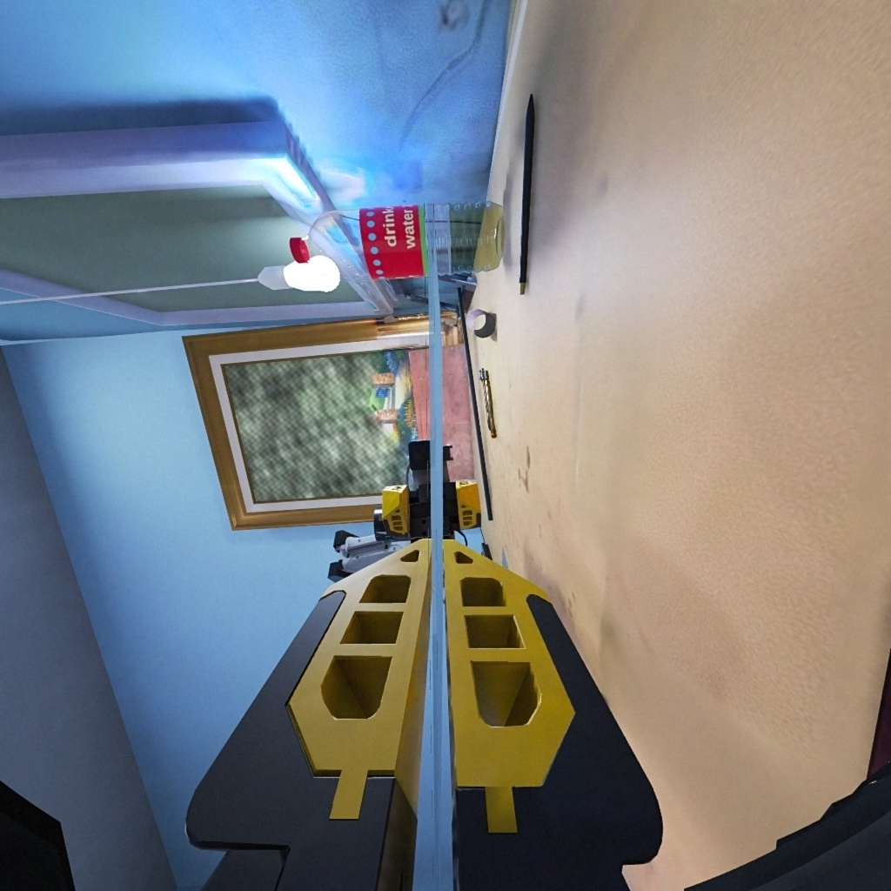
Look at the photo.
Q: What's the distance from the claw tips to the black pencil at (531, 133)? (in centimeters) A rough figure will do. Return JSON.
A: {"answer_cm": 35}
